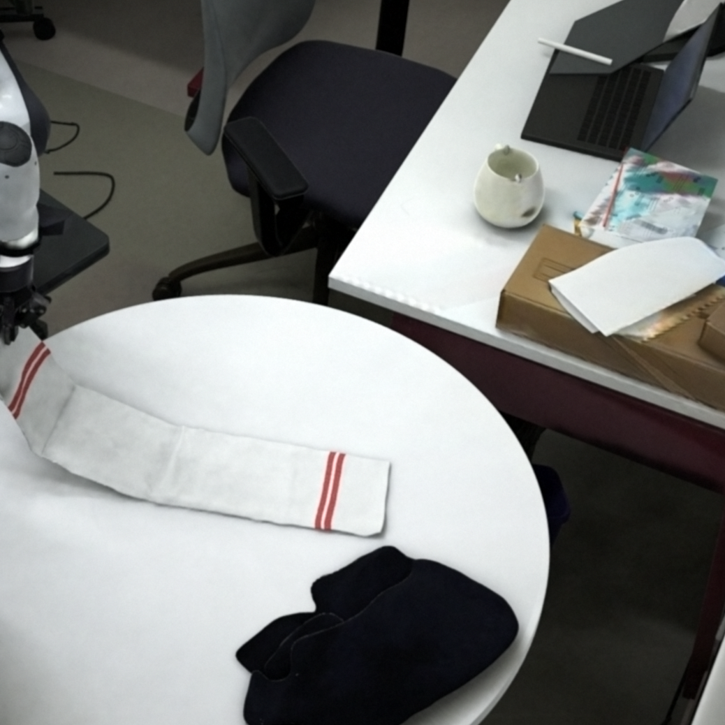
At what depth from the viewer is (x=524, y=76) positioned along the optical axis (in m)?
3.059

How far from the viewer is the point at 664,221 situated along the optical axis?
107.00 inches

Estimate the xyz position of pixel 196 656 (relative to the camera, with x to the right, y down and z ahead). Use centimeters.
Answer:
(-21.9, 38.7, 216.6)

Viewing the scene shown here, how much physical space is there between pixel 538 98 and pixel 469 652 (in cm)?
122.4

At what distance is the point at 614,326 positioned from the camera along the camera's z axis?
97.74 inches

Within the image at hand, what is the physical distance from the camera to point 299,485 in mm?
2363

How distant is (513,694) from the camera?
300.6 cm

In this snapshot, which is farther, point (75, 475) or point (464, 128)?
point (464, 128)

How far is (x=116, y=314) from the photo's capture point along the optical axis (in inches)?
101.77

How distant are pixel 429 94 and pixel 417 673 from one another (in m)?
1.586

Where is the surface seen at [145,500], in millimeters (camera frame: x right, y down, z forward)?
(-308, 196, 2338)

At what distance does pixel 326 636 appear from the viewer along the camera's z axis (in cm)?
215.5

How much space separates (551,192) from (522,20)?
501mm

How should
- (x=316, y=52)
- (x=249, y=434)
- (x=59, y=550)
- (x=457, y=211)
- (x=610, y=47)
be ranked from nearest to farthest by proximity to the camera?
(x=59, y=550) → (x=249, y=434) → (x=457, y=211) → (x=610, y=47) → (x=316, y=52)

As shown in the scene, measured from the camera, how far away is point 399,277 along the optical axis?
2.677 metres

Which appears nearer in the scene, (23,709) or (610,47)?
(23,709)

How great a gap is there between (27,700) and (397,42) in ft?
6.393
